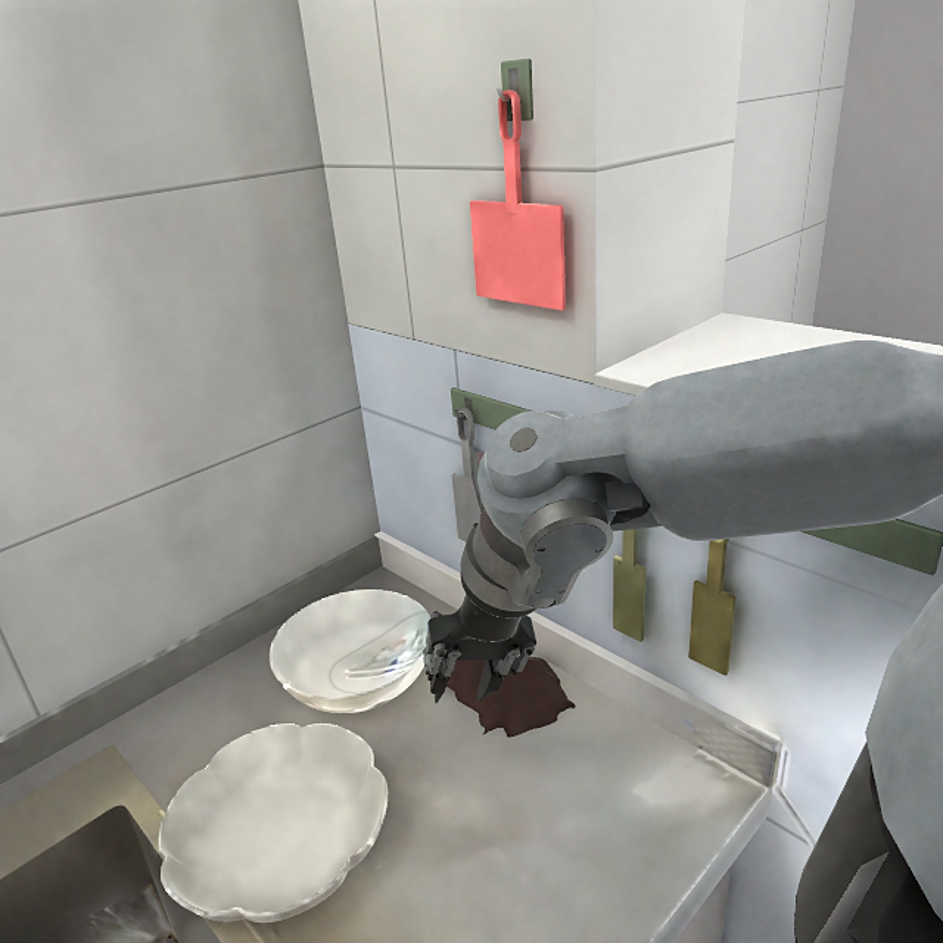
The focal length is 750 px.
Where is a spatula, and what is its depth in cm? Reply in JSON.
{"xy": [535, 257], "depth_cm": 67.2}
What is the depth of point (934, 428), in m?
0.38
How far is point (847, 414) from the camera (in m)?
0.39
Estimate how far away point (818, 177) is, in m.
1.78
